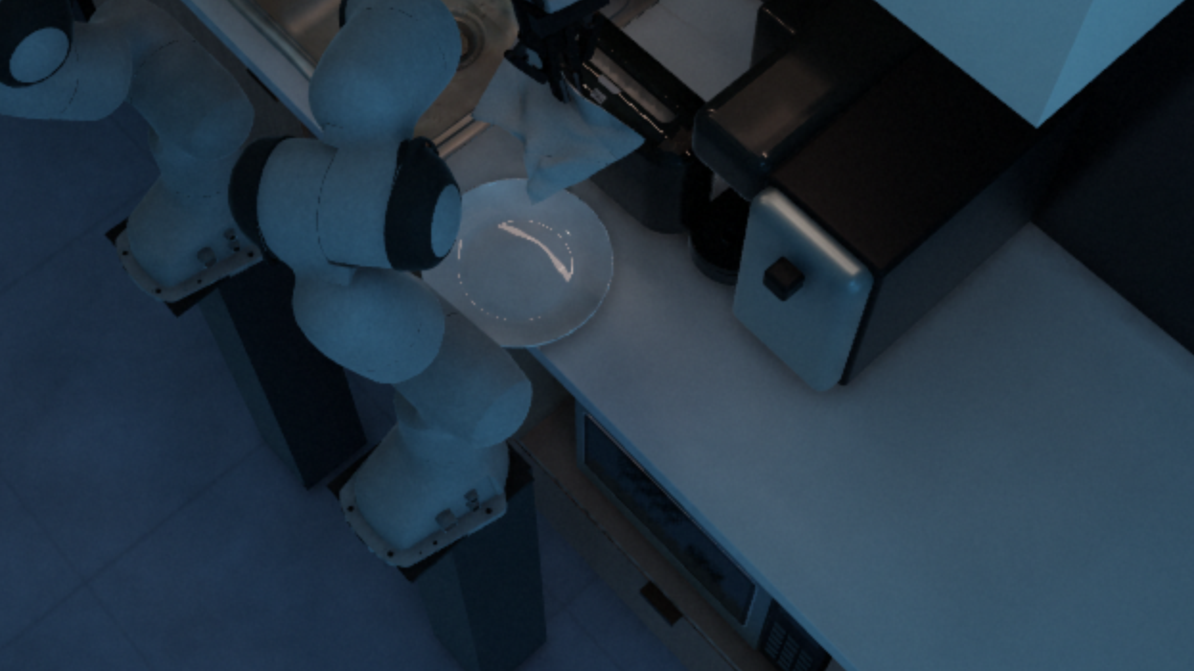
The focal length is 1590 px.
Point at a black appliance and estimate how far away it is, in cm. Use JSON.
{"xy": [767, 133], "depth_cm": 186.7}
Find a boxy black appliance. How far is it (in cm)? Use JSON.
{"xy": [861, 209], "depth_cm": 181.4}
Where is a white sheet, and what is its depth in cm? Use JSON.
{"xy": [577, 152], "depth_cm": 193.7}
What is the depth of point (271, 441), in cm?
288.4
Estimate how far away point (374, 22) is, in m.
1.457
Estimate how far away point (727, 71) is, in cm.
228.6
